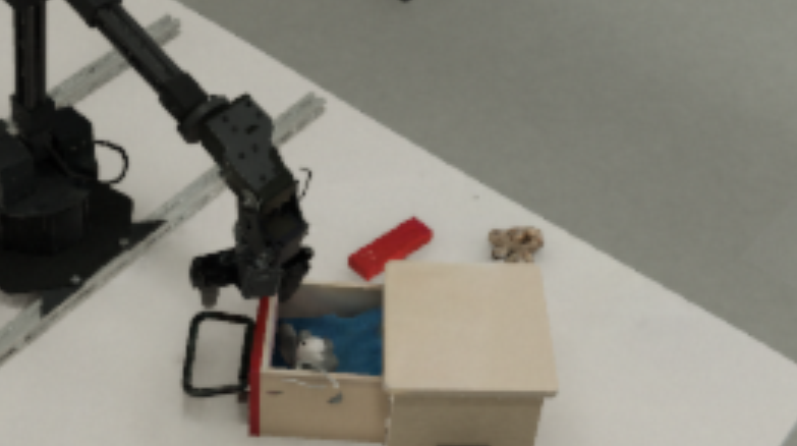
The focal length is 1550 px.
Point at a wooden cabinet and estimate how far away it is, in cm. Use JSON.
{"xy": [471, 371], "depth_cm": 134.1}
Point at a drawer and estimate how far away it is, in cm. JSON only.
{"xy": [288, 413], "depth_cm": 136.9}
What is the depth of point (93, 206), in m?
1.532
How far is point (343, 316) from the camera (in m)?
1.441
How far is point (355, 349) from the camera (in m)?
1.409
